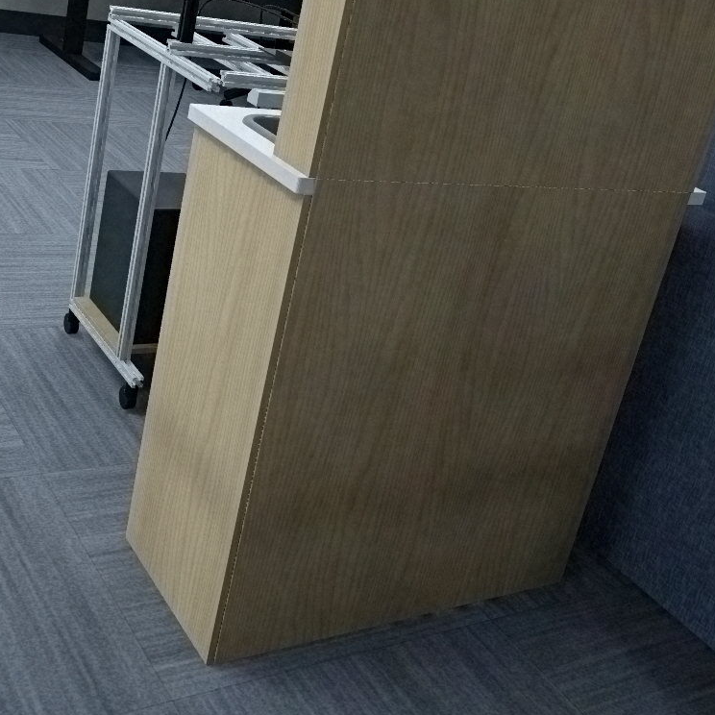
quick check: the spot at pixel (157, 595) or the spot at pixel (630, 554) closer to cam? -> It's the spot at pixel (157, 595).
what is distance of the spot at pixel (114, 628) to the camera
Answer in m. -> Its depth is about 1.40 m.
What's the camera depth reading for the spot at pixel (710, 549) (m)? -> 1.64 m, roughly.
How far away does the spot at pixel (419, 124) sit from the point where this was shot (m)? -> About 1.17 m.
